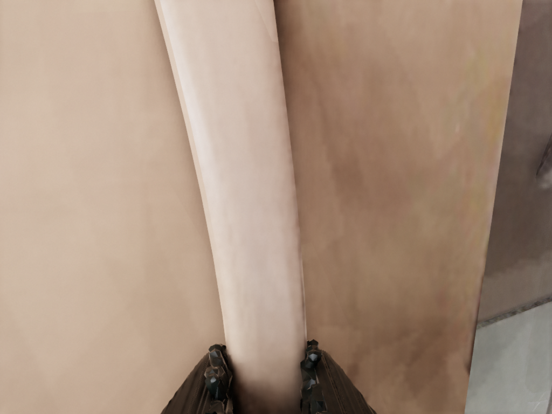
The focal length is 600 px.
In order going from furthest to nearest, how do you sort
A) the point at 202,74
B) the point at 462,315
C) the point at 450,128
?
the point at 462,315, the point at 450,128, the point at 202,74

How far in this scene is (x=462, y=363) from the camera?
0.151 meters

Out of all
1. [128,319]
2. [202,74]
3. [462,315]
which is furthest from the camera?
[462,315]

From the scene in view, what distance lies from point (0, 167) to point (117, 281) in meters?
0.026

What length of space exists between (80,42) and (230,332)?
0.045 meters

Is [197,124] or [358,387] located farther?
[358,387]

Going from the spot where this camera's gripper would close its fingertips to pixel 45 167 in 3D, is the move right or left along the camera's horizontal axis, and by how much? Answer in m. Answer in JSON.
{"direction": "left", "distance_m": 0.032}

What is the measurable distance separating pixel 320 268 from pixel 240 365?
0.126ft

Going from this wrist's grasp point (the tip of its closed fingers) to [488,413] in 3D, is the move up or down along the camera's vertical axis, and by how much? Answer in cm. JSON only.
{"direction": "down", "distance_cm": 13.8}

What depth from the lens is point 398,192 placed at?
121 mm

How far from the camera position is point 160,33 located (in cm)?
8.8

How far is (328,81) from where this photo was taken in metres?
0.104

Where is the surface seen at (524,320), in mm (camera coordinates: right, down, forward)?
(192, 88, 463)

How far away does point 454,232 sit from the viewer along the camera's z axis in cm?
13.3

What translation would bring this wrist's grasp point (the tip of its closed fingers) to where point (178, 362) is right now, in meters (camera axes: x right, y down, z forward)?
(-0.016, 0.000, 0.011)

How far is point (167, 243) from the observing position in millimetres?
100

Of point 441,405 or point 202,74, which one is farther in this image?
point 441,405

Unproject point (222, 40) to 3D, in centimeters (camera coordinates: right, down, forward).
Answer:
(-0.7, -2.2, 7.8)

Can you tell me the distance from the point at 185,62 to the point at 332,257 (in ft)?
0.182

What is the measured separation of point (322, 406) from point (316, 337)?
0.048 m

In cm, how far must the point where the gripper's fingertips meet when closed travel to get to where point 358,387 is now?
4.4

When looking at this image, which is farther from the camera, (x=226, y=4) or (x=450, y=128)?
(x=450, y=128)

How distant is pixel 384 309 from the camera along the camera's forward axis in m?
0.131

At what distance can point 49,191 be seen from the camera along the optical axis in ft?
0.288

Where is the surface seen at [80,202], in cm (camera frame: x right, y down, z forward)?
(-3.0, -0.1, 9.0)

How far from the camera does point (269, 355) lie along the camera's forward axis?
8.4cm

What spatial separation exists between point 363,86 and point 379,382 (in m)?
0.069
